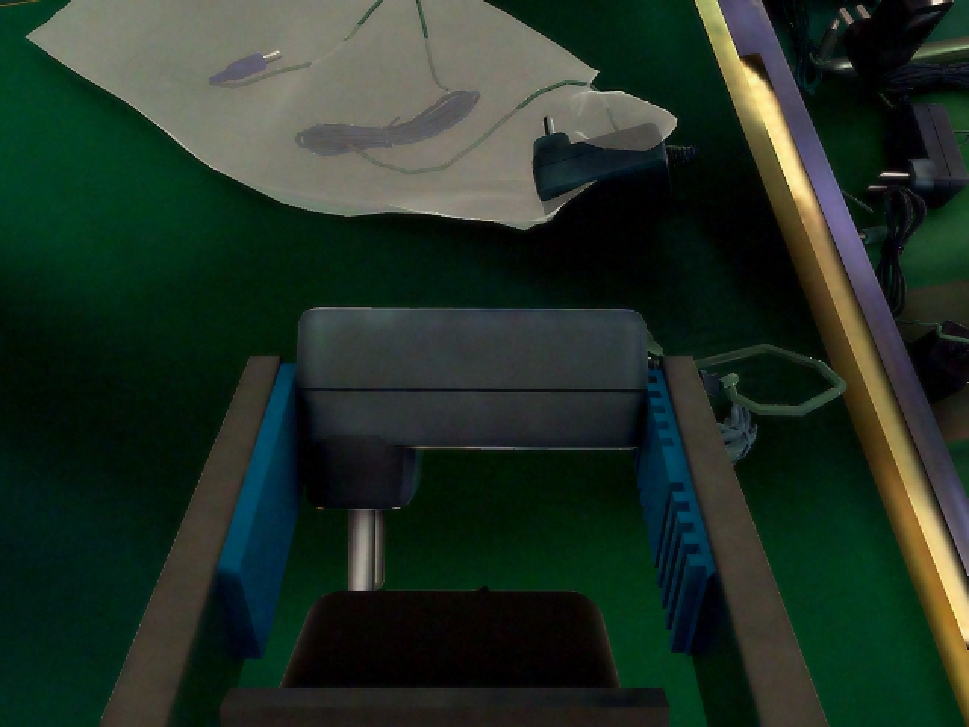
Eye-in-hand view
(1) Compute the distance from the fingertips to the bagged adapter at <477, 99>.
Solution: The bagged adapter at <477, 99> is 311 millimetres away.
